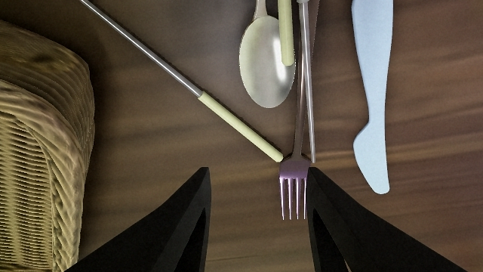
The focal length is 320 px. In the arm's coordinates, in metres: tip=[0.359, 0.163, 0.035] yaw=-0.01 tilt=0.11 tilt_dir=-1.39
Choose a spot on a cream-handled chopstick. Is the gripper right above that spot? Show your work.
Cream-handled chopstick: pixel (210, 101)
Going straight down, the gripper lands at: (252, 67)
Offset right in the image ≈ -0.028 m
Offset up in the image ≈ -0.025 m
Image right, in the arm's axes = (cos(yaw), sin(yaw)) = (cos(-0.01), sin(-0.01)) = (1.000, -0.010)
Image up, in the arm's axes = (-sin(yaw), cos(yaw)) = (0.010, 1.000)
Move = offset right × image right + offset up × image up = -0.028 × (1.000, -0.010) + (-0.025) × (0.010, 1.000) = (-0.028, -0.025) m
Goal = tip + move = (0.359, 0.163) + (-0.028, -0.025) = (0.331, 0.138) m
Length of the move = √((-0.028)² + (-0.025)²) = 0.038 m
Lined up (within 0.02 m)? 0.038 ≥ 0.02, so no
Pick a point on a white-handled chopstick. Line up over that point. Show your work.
White-handled chopstick: pixel (306, 51)
Going straight down, the gripper lands at: (252, 67)
Offset right in the image ≈ 0.029 m
Offset up in the image ≈ 0.011 m
Image right, in the arm's axes = (cos(yaw), sin(yaw)) = (cos(-0.01), sin(-0.01)) = (1.000, -0.010)
Image up, in the arm's axes = (-sin(yaw), cos(yaw)) = (0.010, 1.000)
Move = offset right × image right + offset up × image up = 0.029 × (1.000, -0.010) + 0.011 × (0.010, 1.000) = (0.029, 0.011) m
Goal = tip + move = (0.359, 0.163) + (0.029, 0.011) = (0.388, 0.174) m
Length of the move = √(0.029² + 0.011²) = 0.031 m
Lined up before the move (within 0.02 m)? 0.031 ≥ 0.02, so no
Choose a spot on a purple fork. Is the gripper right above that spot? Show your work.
Purple fork: pixel (290, 172)
Going straight down, the gripper lands at: (252, 67)
Offset right in the image ≈ 0.030 m
Offset up in the image ≈ -0.096 m
Image right, in the arm's axes = (cos(yaw), sin(yaw)) = (cos(-0.01), sin(-0.01)) = (1.000, -0.010)
Image up, in the arm's axes = (-sin(yaw), cos(yaw)) = (0.010, 1.000)
Move = offset right × image right + offset up × image up = 0.030 × (1.000, -0.010) + (-0.096) × (0.010, 1.000) = (0.029, -0.096) m
Goal = tip + move = (0.359, 0.163) + (0.029, -0.096) = (0.388, 0.067) m
Length of the move = √(0.029² + (-0.096)²) = 0.100 m
Lined up (within 0.02 m)? 0.100 ≥ 0.02, so no
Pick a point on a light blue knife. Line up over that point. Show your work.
Light blue knife: pixel (370, 156)
Going straight down, the gripper lands at: (252, 67)
Offset right in the image ≈ 0.089 m
Offset up in the image ≈ -0.079 m
Image right, in the arm's axes = (cos(yaw), sin(yaw)) = (cos(-0.01), sin(-0.01)) = (1.000, -0.010)
Image up, in the arm's axes = (-sin(yaw), cos(yaw)) = (0.010, 1.000)
Move = offset right × image right + offset up × image up = 0.089 × (1.000, -0.010) + (-0.079) × (0.010, 1.000) = (0.088, -0.080) m
Goal = tip + move = (0.359, 0.163) + (0.088, -0.080) = (0.447, 0.083) m
Length of the move = √(0.088² + (-0.080)²) = 0.119 m
Lined up before the move (within 0.02 m)? 0.119 ≥ 0.02, so no
